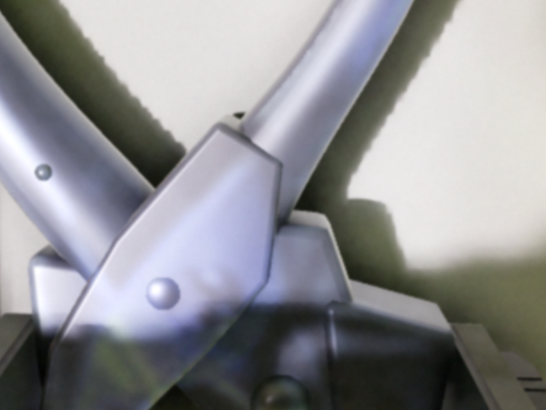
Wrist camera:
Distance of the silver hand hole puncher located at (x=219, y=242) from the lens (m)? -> ~0.134 meters
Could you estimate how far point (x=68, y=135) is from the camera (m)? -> ~0.135 meters
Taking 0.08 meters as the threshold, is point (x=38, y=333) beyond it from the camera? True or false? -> true
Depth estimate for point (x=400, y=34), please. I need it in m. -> ~0.150 meters
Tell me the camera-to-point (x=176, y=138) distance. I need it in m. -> ~0.153 meters
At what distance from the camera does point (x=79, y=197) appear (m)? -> ~0.134 meters
